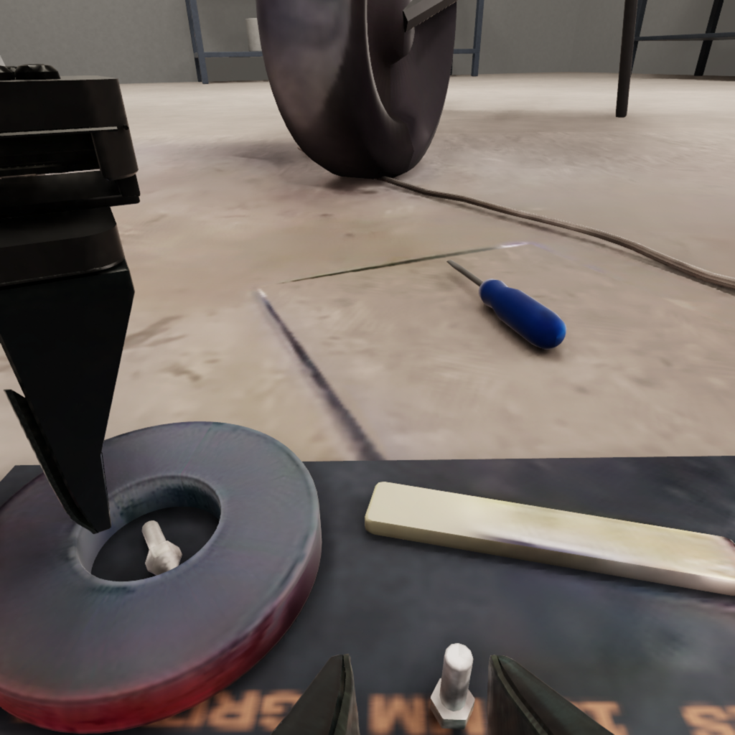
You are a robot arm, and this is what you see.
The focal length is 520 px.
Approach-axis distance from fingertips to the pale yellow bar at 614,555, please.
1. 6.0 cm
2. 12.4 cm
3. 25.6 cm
1
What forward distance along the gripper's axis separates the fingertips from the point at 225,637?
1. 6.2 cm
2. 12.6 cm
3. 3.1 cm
3
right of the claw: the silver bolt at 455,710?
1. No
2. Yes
2
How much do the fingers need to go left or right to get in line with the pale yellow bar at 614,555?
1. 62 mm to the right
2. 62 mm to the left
1
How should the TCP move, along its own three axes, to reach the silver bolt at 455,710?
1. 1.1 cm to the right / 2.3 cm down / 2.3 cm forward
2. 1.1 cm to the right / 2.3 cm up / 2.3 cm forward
1
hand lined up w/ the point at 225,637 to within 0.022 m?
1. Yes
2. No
2
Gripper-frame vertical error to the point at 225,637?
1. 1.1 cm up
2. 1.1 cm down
2
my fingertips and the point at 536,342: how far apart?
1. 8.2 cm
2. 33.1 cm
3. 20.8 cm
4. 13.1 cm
3
